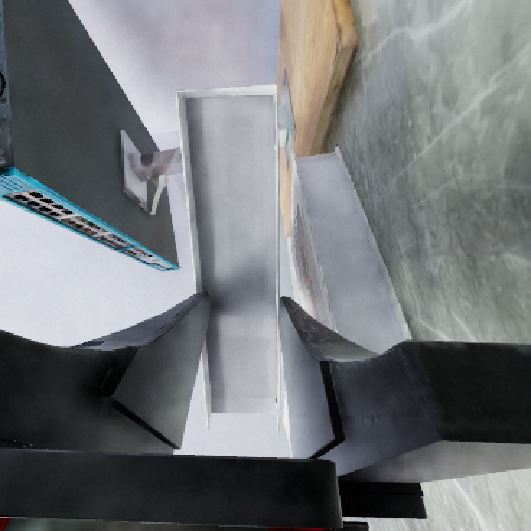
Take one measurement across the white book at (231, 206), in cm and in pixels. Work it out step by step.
Real size ≈ 16.8 cm
Edges: (227, 88), (238, 413)
Size in pixels = √((238 - 227)² + (413 - 88)²) = 325 px
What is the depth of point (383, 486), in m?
0.063
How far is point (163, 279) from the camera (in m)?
0.718
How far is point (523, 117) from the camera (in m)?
0.091
